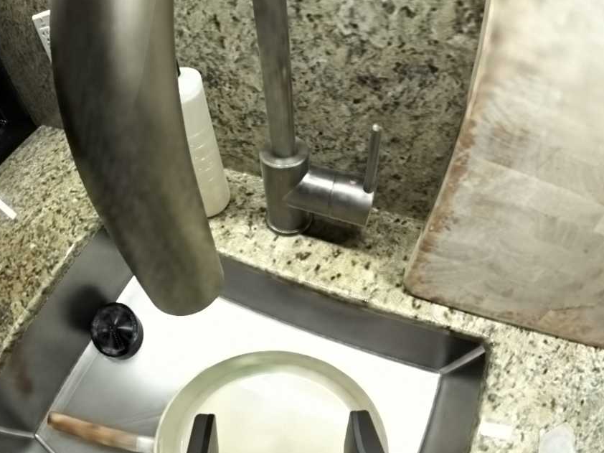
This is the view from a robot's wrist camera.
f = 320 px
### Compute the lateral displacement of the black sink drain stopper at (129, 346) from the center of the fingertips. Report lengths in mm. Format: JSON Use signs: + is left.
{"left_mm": 209}

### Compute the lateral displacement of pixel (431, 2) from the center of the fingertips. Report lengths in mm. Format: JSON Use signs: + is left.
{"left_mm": -118}

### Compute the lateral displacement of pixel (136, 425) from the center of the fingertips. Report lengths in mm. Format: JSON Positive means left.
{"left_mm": 192}

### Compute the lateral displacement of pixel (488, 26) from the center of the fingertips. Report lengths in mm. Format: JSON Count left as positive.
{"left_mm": -131}

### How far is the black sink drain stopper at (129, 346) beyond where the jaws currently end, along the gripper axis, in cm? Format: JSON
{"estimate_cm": 31.3}

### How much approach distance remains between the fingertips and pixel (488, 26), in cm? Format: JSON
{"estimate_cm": 7.2}

